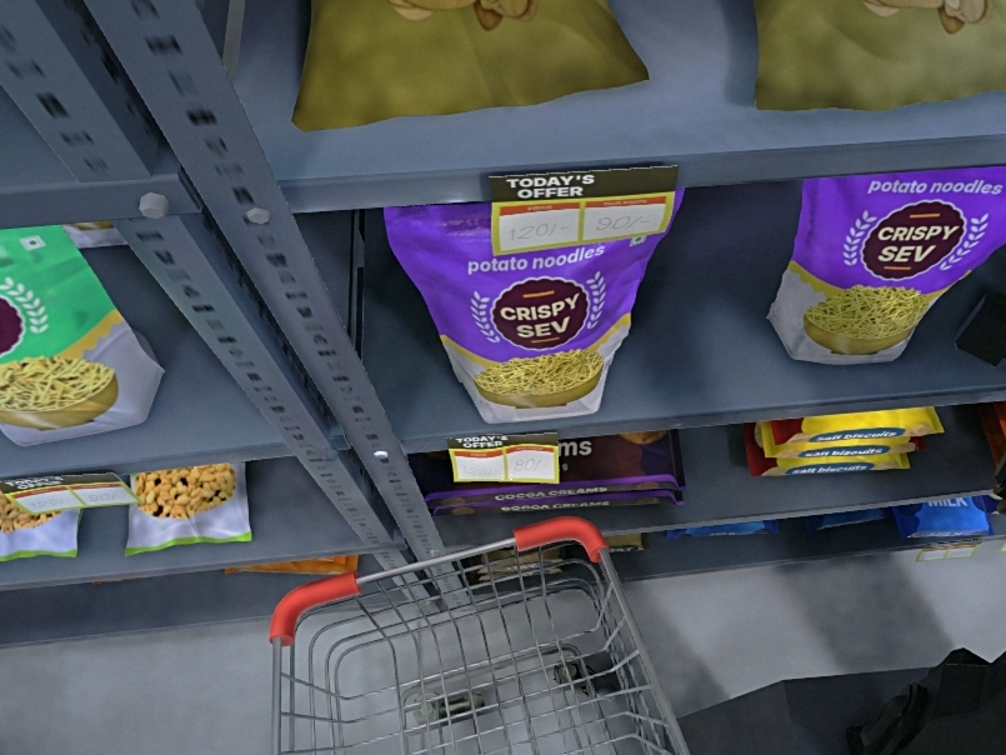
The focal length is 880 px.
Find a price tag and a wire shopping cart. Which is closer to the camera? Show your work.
Price tag: at (544, 203), depth ≈ 48.4 cm
Wire shopping cart: at (461, 704), depth ≈ 138.4 cm
Depths: 48.4 < 138.4
Answer: price tag
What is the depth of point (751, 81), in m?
0.500
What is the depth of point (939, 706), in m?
0.551
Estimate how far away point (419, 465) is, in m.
1.071
